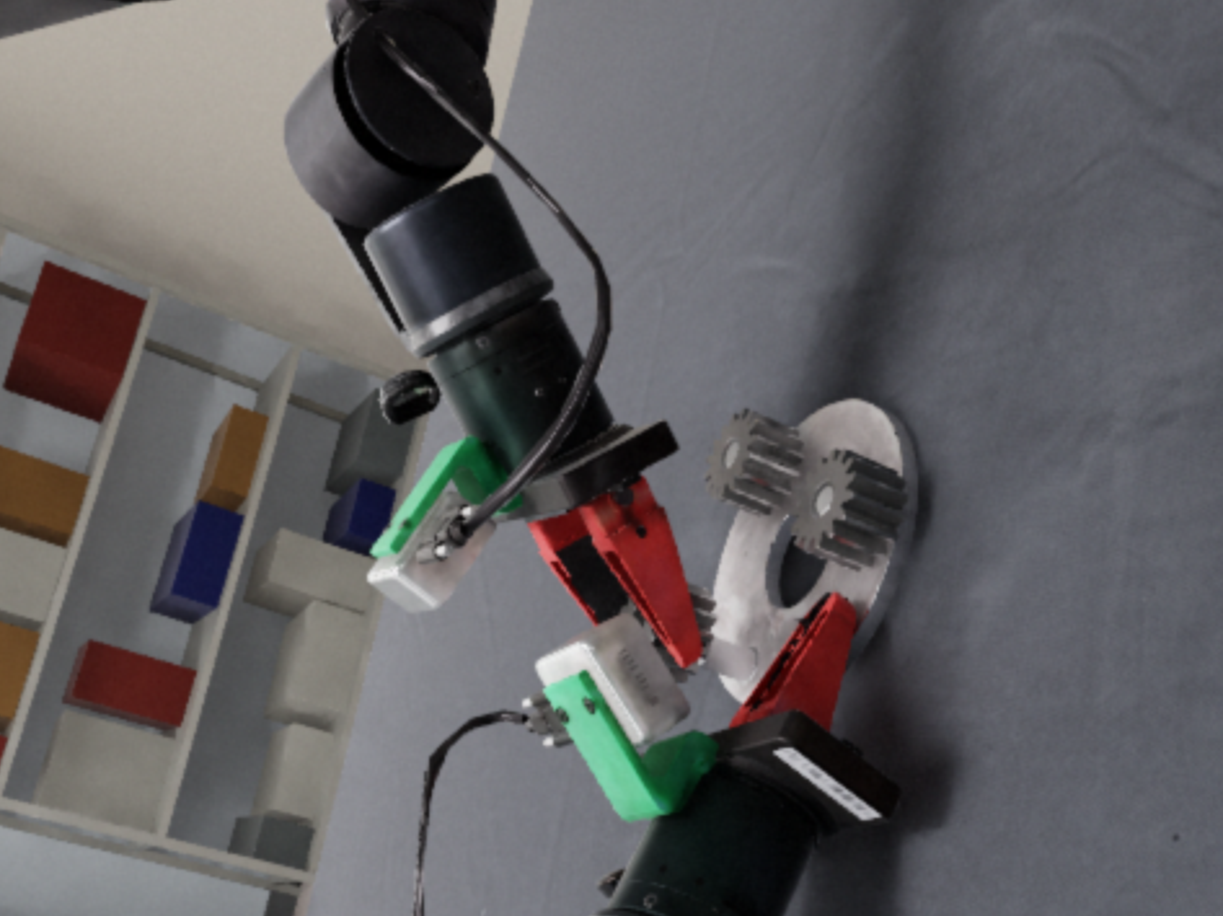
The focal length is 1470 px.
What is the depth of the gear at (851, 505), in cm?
55.6
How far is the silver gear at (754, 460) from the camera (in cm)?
65.0
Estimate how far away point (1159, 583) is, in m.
0.444
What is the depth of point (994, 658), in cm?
50.3
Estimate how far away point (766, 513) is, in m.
0.657
